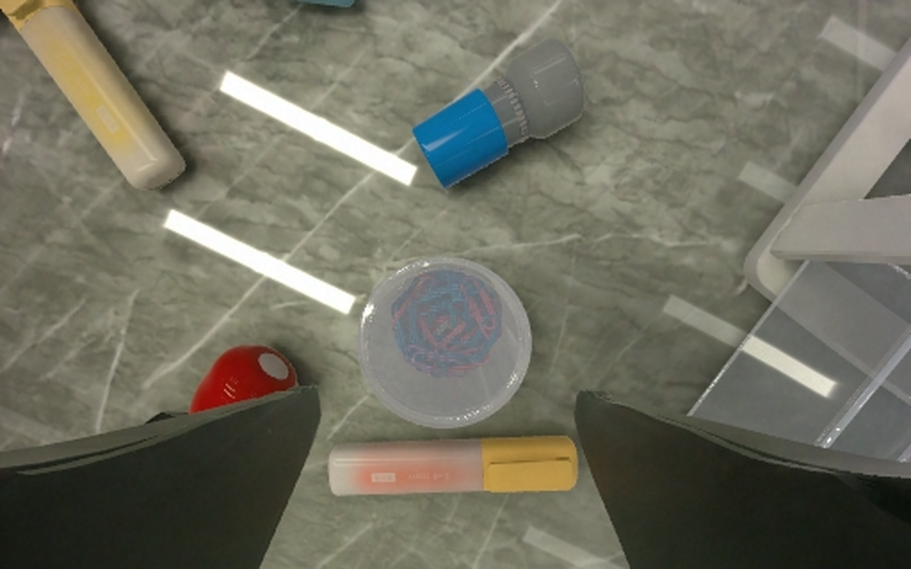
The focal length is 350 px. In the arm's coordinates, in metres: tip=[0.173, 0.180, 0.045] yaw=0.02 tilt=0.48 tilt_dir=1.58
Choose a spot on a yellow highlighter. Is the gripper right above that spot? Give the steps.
Yellow highlighter: at (54, 32)
Where the gripper would land: (449, 354)
Gap right in the image ≈ -0.159 m
Gap up in the image ≈ 0.123 m
Image right, in the arm's axes = (cos(yaw), sin(yaw)) = (cos(0.02), sin(0.02)) = (1.000, 0.020)
Image up, in the arm's axes = (-sin(yaw), cos(yaw)) = (-0.020, 1.000)
Move = gap right × image right + gap up × image up = -0.159 × (1.000, 0.020) + 0.123 × (-0.020, 1.000) = (-0.161, 0.120) m
Goal = tip + move = (0.173, 0.180) + (-0.161, 0.120) = (0.012, 0.300) m
Distance to move = √((-0.161)² + 0.120²) = 0.201 m
Lined up (within 0.02 m)? 0.201 ≥ 0.02, so no
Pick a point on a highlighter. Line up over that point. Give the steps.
Highlighter: at (388, 463)
Where the gripper would land: (449, 354)
Gap right in the image ≈ -0.029 m
Gap up in the image ≈ -0.063 m
Image right, in the arm's axes = (cos(yaw), sin(yaw)) = (cos(0.02), sin(0.02)) = (1.000, 0.020)
Image up, in the arm's axes = (-sin(yaw), cos(yaw)) = (-0.020, 1.000)
Move = gap right × image right + gap up × image up = -0.029 × (1.000, 0.020) + (-0.063) × (-0.020, 1.000) = (-0.028, -0.064) m
Goal = tip + move = (0.173, 0.180) + (-0.028, -0.064) = (0.145, 0.116) m
Distance to move = √((-0.028)² + (-0.064)²) = 0.070 m
Already lined up (within 0.02 m)? 0.070 ≥ 0.02, so no
